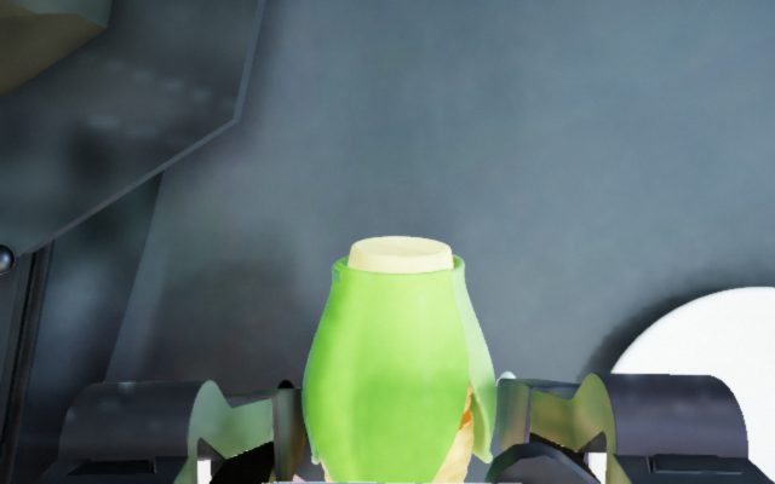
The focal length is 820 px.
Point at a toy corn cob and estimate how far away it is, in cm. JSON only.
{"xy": [422, 416], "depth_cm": 16.9}
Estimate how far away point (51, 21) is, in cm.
20.0
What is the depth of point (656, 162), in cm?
24.7
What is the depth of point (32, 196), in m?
0.229
